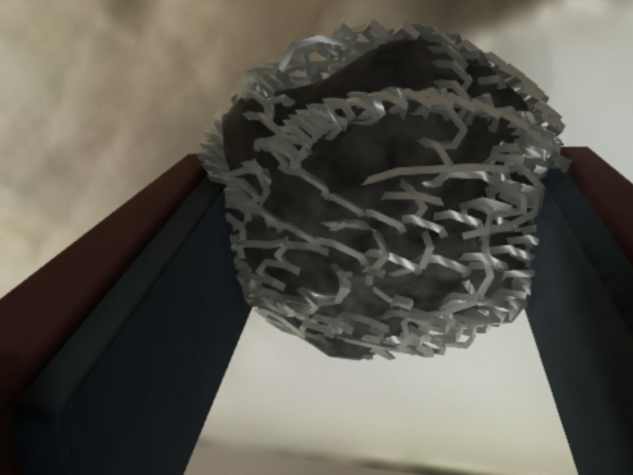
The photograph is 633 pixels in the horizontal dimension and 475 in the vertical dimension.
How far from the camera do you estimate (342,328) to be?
9.7cm

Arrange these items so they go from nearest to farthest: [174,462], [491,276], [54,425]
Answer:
[54,425] → [174,462] → [491,276]

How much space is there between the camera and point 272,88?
0.091 meters

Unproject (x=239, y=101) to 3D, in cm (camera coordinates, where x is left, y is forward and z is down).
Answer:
(0.9, 9.5, -1.5)

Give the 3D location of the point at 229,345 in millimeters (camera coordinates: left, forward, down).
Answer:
(10, 94, 12)

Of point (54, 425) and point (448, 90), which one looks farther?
point (448, 90)

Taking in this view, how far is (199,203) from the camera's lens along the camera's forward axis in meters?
0.087

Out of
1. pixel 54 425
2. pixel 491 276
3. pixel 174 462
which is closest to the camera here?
pixel 54 425

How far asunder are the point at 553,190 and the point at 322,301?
1.14 inches

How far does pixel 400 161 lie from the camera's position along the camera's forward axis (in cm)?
8.7

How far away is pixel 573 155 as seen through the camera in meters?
0.095

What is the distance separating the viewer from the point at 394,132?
0.285 feet

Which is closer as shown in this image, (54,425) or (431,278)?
(54,425)

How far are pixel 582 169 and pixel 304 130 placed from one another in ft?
0.099

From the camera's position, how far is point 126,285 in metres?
0.066

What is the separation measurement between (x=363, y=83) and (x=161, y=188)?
2.4 cm

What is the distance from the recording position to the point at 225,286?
92 mm

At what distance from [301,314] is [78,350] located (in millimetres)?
45

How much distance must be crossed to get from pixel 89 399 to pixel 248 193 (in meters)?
0.043

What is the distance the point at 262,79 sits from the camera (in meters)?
0.091

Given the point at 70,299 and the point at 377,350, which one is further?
the point at 377,350

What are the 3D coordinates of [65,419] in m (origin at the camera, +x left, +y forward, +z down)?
(0.015, 0.049, 0.011)

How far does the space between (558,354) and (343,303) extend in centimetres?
2.7
